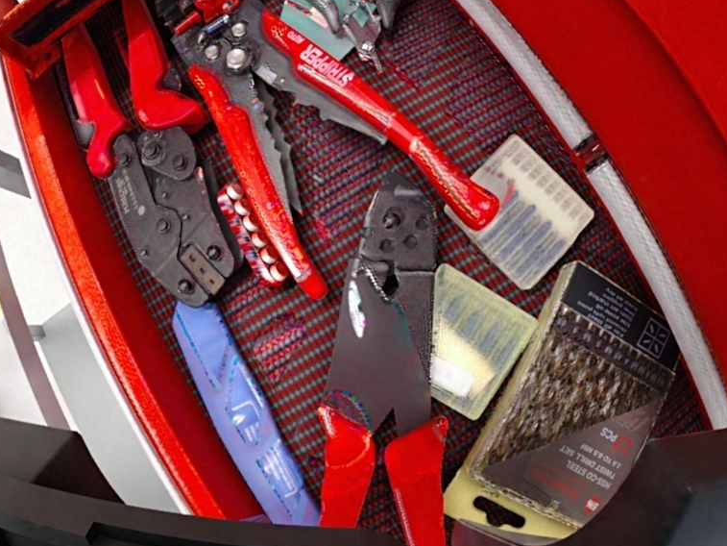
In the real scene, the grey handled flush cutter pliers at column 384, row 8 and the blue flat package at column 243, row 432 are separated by twenty-one centimetres, point to point.
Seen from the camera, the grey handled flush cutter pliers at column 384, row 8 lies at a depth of twenty-one centimetres.
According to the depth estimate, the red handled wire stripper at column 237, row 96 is twenty-one centimetres from the camera.
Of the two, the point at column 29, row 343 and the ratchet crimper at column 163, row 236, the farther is the point at column 29, row 343.
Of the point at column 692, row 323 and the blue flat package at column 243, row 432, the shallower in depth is the point at column 692, row 323.
